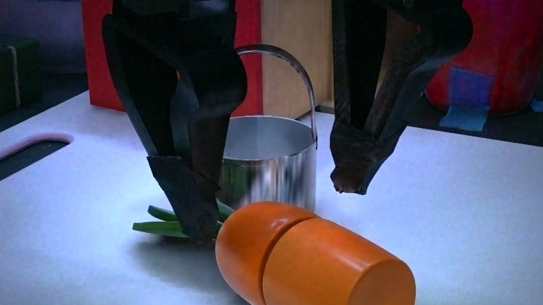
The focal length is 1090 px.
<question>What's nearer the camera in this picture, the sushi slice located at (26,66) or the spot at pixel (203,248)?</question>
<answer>spot at pixel (203,248)</answer>
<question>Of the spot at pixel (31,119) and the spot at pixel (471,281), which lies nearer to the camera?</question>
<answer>spot at pixel (471,281)</answer>
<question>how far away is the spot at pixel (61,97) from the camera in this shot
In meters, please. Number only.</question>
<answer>0.656</answer>
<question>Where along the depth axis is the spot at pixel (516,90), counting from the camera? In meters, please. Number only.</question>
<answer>0.621</answer>
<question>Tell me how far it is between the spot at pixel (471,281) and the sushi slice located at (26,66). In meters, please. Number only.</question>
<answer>0.317</answer>
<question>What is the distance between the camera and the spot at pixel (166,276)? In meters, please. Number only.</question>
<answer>0.429</answer>
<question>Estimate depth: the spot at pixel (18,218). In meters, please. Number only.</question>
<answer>0.480</answer>
